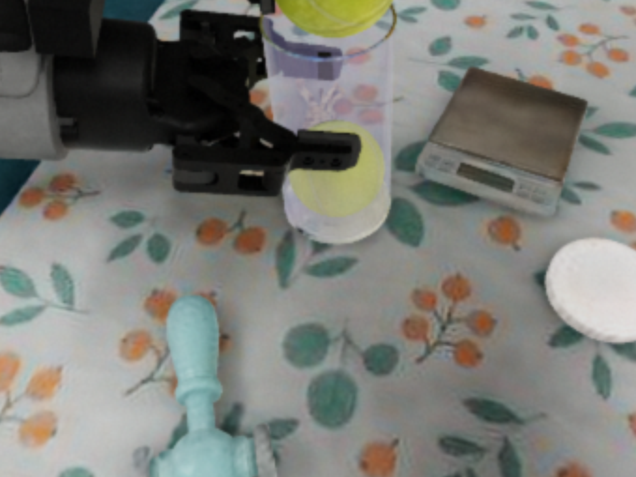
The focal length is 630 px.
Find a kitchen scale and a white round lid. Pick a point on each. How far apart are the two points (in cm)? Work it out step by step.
Kitchen scale: at (477, 144), depth ≈ 47.9 cm
White round lid: at (635, 289), depth ≈ 41.1 cm
Difference in the image plane ≈ 13.5 cm
Depth difference = 47.9 − 41.1 = 6.8 cm
Straight-line distance = √(difference in the image plane² + depth difference²) = √(13.5² + 6.8²) = 15.1 cm
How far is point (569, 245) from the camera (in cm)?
43.2
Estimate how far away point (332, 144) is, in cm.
35.8
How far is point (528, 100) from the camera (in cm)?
51.2
